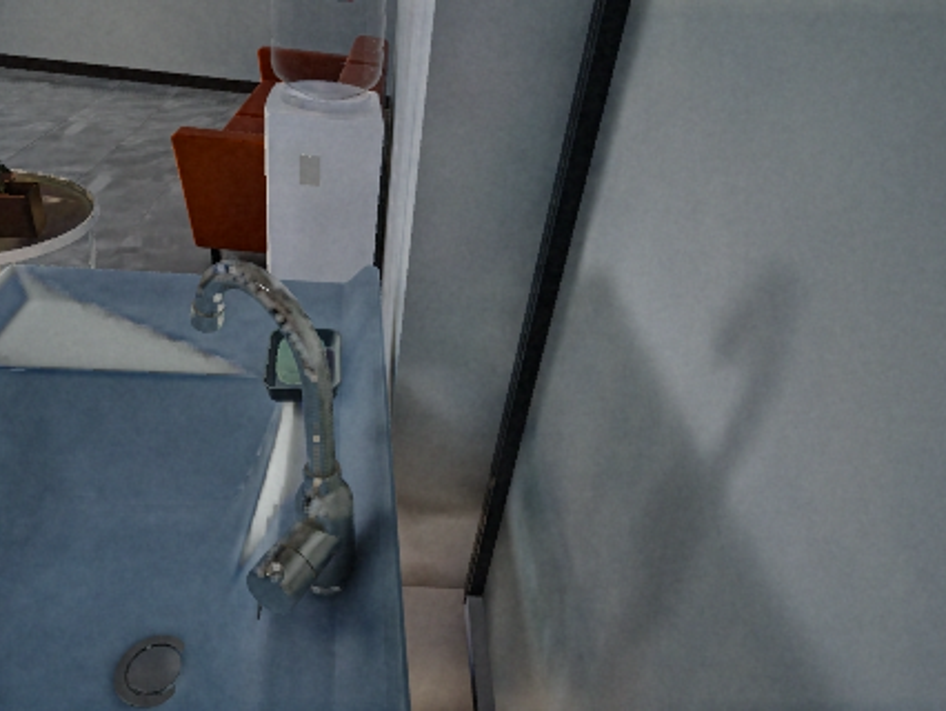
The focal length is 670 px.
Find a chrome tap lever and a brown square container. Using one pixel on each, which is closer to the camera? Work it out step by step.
Chrome tap lever: at (283, 589), depth: about 47.6 cm
Brown square container: at (27, 203), depth: about 171.2 cm
Comparison: 47.6 < 171.2
Closer: chrome tap lever
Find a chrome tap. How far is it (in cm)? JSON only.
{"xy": [331, 563], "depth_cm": 53.8}
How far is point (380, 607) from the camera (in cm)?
50.1
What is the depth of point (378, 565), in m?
0.533
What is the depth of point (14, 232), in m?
1.746
